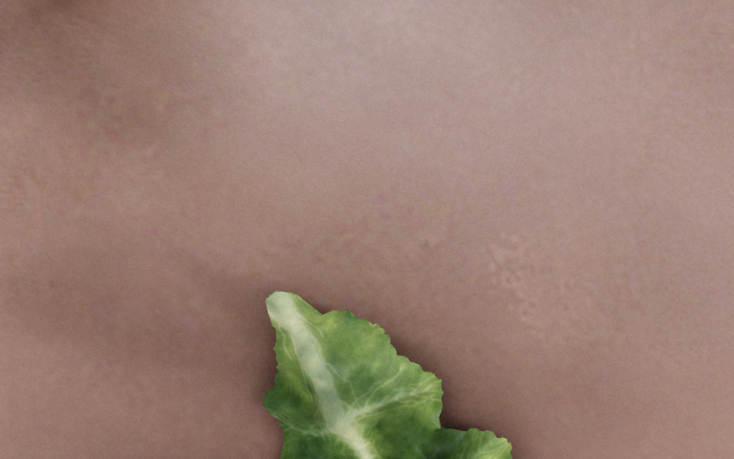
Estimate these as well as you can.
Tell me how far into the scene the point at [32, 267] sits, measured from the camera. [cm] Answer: 24.8 centimeters
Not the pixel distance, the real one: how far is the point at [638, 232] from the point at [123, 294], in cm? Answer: 19.4 centimeters
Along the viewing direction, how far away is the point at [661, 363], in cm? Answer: 25.8 centimeters
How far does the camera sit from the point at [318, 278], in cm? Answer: 25.1 centimeters
